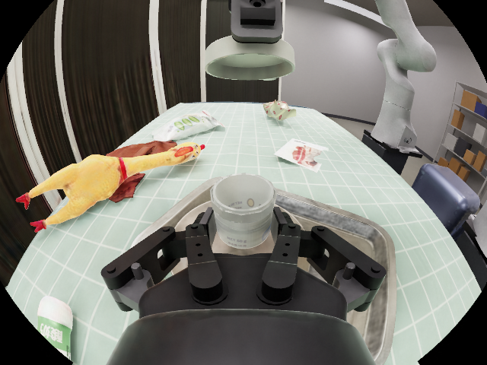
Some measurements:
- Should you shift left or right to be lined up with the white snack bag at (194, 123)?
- Left
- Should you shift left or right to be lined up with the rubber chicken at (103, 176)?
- Left
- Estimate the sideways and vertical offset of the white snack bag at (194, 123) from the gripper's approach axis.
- Left: 125 millimeters and up: 113 millimeters
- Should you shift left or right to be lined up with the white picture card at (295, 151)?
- Right
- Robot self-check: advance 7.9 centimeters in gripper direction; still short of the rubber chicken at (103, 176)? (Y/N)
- N
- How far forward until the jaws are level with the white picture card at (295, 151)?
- 225 millimeters
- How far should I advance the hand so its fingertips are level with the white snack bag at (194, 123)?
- 306 millimeters
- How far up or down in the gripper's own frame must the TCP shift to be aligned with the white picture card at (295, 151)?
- Up: 46 millimeters
